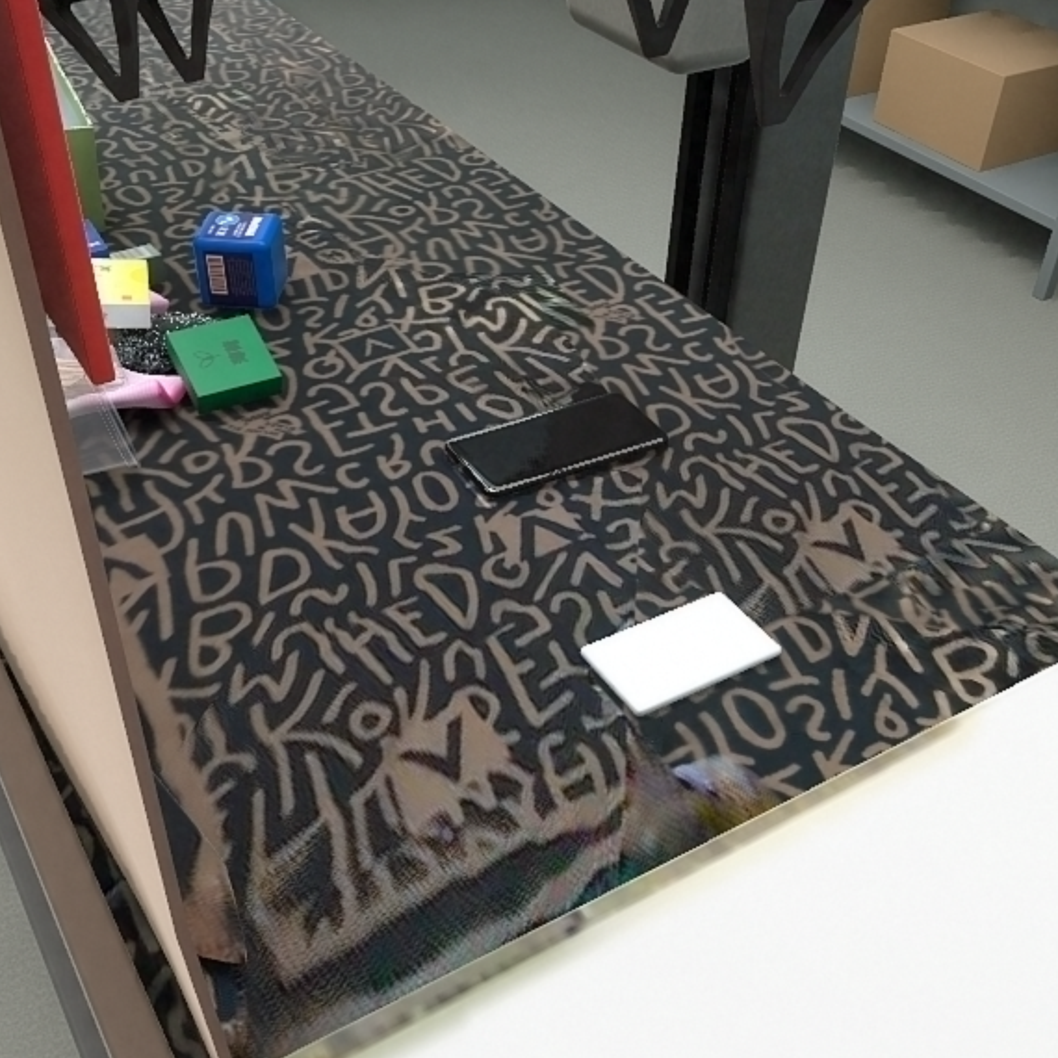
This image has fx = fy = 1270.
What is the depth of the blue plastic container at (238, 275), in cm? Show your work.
True size ~ 6.8 cm
Edges: (240, 213), (240, 307)
Size in pixels = 307 - 213 = 94 px
Distance from the camera = focal length * true size / size in pixels = 1270 * 6.8 / 94 = 91.9 cm
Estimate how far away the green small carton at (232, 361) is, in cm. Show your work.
True size ~ 6.1 cm
Edges: (179, 374), (269, 352)
Size in pixels = sqrt((269 - 179)**2 + (374 - 352)**2) = 93 px
Distance from the camera = focal length * true size / size in pixels = 1270 * 6.1 / 93 = 83.3 cm
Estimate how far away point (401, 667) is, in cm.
66.7
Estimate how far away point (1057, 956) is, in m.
0.349
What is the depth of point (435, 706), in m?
0.646
